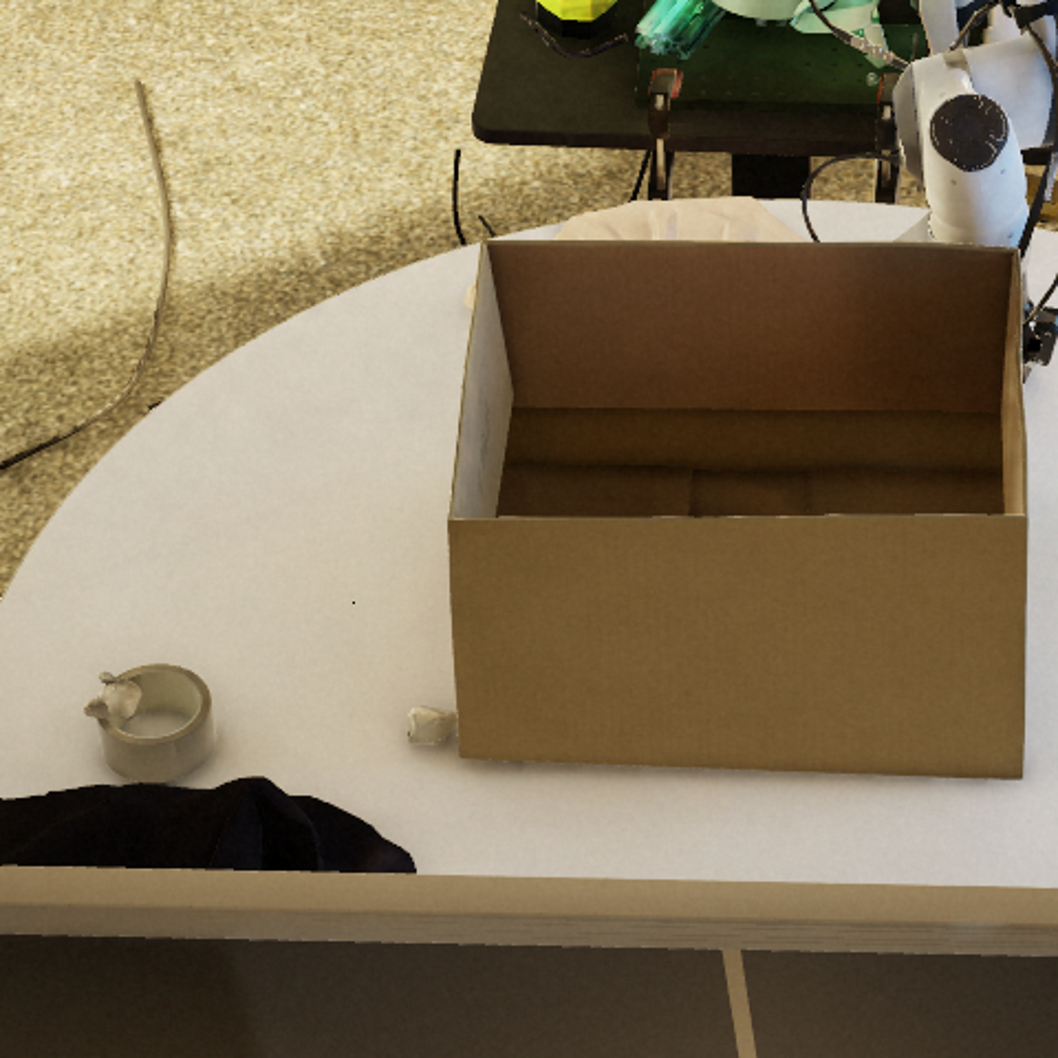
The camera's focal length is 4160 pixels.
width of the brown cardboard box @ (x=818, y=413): 0.49 metres.
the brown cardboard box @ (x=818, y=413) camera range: 3.67 metres.
